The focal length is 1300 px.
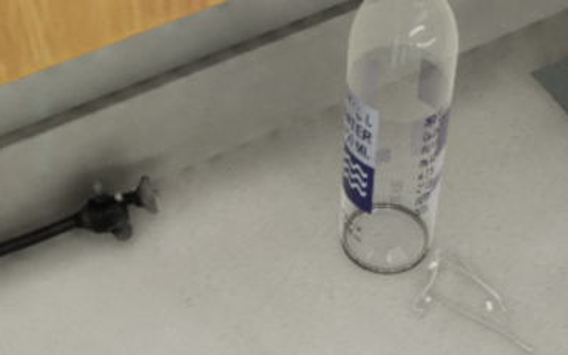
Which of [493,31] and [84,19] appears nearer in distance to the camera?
[84,19]

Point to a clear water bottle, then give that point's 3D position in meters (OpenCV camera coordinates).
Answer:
(414, 105), at (0.086, -0.047, 0.860)

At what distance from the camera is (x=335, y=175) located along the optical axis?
1.075 metres

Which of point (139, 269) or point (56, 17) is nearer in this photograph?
point (56, 17)

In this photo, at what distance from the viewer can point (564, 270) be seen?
101.0cm

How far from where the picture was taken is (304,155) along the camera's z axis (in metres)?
1.089

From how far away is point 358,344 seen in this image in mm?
966

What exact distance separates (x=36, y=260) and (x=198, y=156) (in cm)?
16.1

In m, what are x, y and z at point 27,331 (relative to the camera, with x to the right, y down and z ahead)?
(-0.194, 0.116, 0.976)

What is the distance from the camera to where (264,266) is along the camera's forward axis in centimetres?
101.4

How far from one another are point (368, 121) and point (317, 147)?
215mm

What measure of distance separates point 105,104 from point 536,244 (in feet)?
1.165

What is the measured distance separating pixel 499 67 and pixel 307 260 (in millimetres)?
274

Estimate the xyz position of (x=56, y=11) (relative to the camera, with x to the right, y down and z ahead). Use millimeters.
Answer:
(-76, -56, 437)

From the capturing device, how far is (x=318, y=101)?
3.645 feet

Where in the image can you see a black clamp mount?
(105, 209)

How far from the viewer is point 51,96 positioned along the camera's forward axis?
0.967m

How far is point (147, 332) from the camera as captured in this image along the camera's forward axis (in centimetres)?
97.5

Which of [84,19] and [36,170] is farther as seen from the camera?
[36,170]
